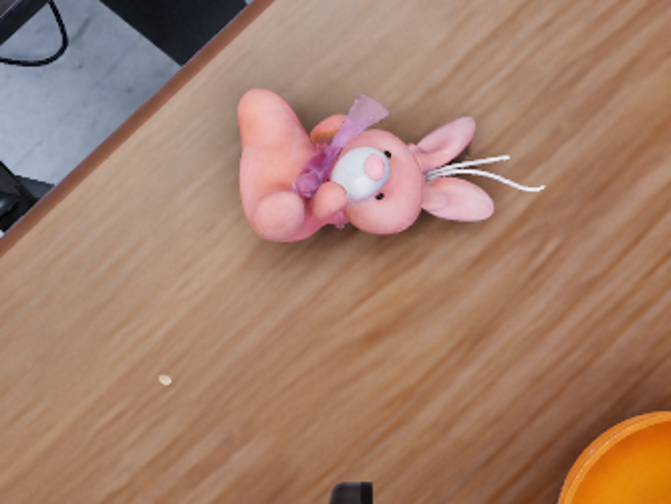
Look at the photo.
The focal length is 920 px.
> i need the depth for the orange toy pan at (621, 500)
That's 313 millimeters.
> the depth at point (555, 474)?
I'd estimate 320 millimeters.
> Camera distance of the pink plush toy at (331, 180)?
Looks like 297 millimeters.
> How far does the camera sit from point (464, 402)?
Roughly 323 millimeters.
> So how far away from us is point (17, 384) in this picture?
336 millimeters or so.
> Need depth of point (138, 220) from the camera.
About 333 millimeters from the camera.
